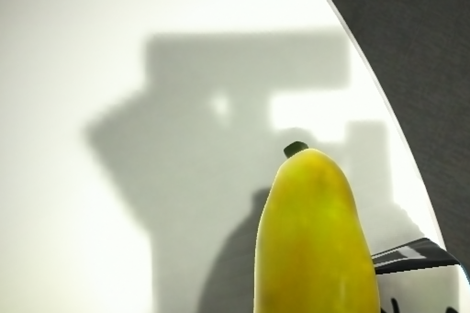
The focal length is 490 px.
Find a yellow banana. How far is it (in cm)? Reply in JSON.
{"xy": [336, 278], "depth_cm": 13.7}
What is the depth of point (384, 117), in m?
0.252
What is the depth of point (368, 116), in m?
0.253
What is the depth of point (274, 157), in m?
0.254
